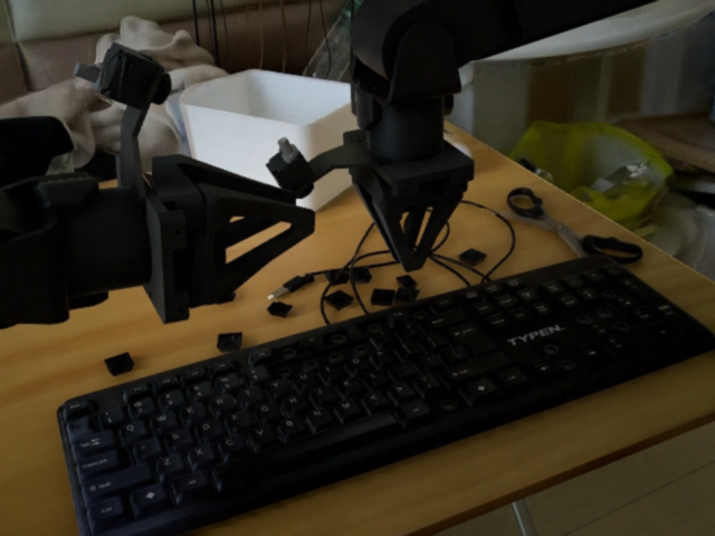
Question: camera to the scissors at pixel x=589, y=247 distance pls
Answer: 28.1 in

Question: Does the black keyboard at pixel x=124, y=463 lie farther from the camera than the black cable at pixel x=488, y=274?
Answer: no

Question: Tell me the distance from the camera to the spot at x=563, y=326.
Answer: 23.7 in

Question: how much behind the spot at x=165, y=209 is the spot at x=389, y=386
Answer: 4.7 in

